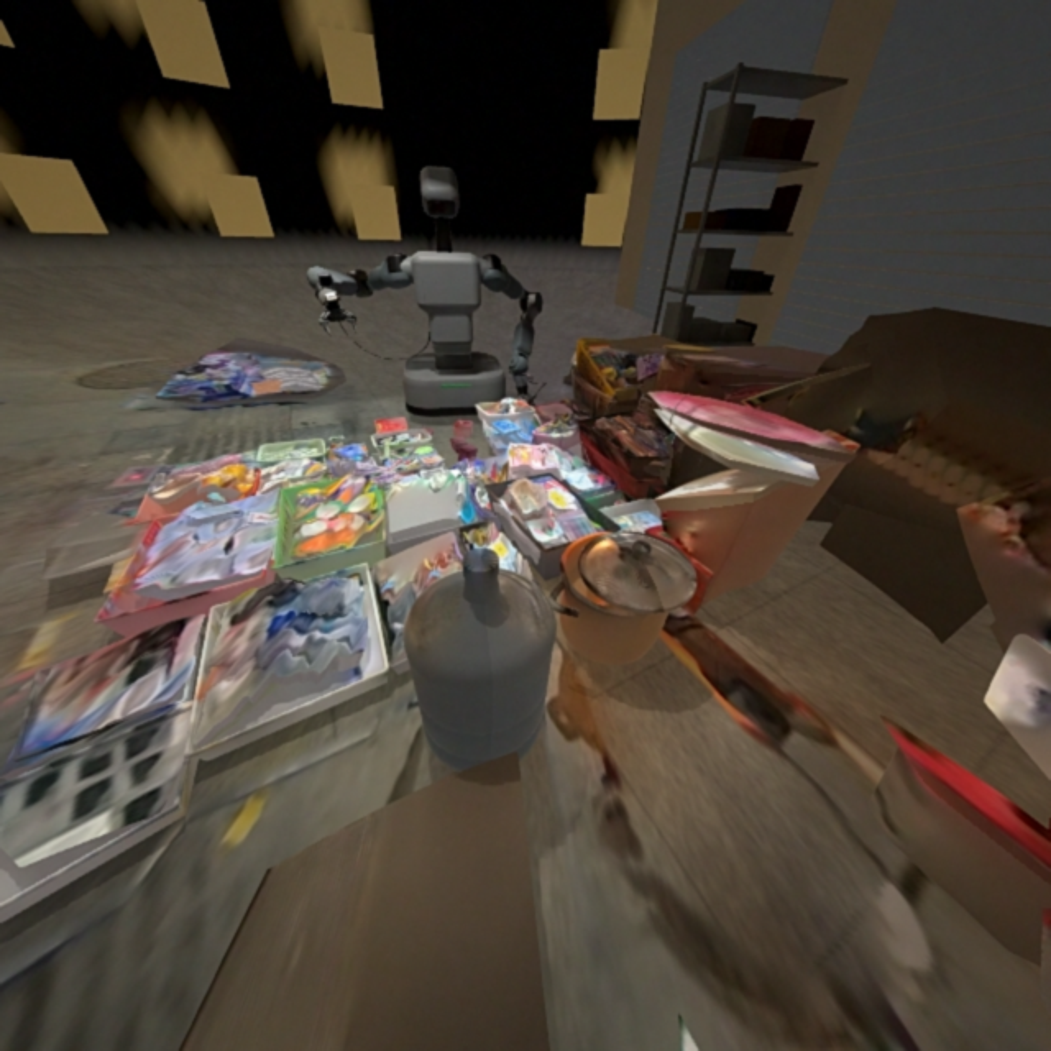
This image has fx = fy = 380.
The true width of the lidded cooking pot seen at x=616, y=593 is 28.9 centimeters.
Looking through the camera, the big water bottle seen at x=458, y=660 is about 59.9 centimeters away.
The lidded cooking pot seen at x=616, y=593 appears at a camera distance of 83.7 centimeters.
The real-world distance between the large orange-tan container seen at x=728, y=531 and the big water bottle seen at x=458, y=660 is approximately 70.6 centimeters.
